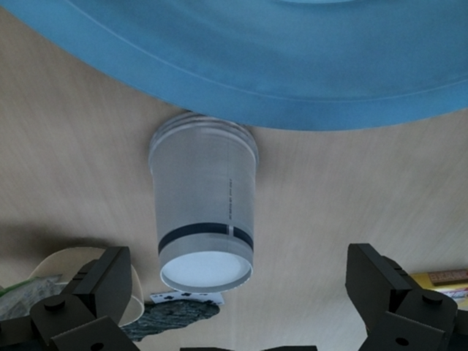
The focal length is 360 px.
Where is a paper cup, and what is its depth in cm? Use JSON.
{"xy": [207, 233], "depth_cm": 19.4}
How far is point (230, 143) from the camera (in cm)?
23.6
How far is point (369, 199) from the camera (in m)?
0.34
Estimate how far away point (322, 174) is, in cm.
30.3
